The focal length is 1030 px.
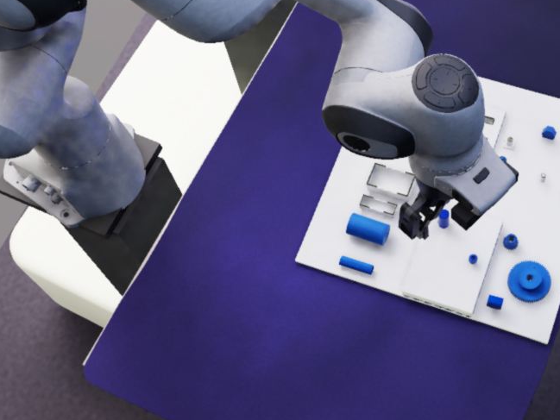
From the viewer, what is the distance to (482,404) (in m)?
1.41

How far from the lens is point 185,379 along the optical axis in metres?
1.49

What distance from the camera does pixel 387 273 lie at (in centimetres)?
150.0

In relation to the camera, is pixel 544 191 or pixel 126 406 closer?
pixel 544 191

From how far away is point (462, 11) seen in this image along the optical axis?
1671 mm

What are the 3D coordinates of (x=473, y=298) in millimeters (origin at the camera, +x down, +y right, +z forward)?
(126, 274, 1453)

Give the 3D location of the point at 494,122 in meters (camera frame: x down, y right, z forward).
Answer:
(-0.134, 0.330, 1.565)

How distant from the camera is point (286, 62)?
167.6cm

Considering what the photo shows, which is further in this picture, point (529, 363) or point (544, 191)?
point (544, 191)

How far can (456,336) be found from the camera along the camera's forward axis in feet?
4.77

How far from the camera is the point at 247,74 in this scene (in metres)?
2.11

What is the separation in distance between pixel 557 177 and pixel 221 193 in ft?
1.68

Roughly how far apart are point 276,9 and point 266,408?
2.416 feet

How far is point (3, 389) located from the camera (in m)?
2.42

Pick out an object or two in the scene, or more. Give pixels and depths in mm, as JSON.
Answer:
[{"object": "large blue cylinder", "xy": [365, 225], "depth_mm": 1500}]

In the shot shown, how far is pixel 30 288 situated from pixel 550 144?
1.42 metres

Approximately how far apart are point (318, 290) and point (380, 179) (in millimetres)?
195

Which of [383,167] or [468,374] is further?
[383,167]
